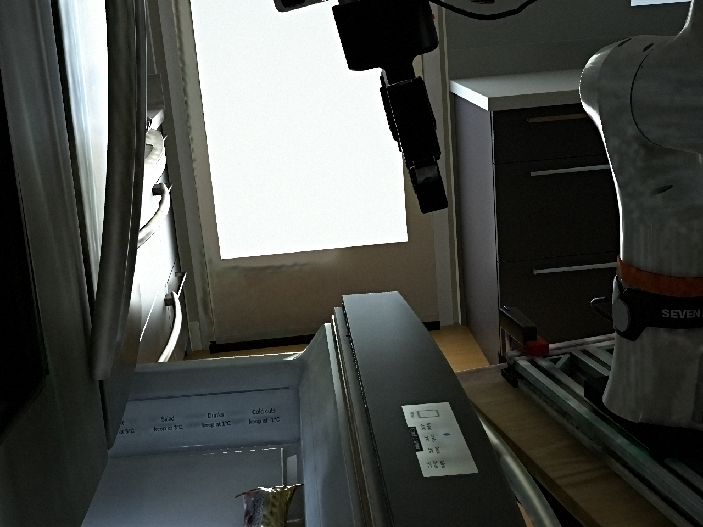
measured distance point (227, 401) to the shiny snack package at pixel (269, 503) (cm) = 23.0
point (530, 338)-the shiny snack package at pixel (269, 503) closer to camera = shiny snack package at pixel (269, 503)
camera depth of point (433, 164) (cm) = 74.0
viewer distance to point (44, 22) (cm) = 72.9
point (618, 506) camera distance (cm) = 96.6
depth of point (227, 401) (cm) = 122.6
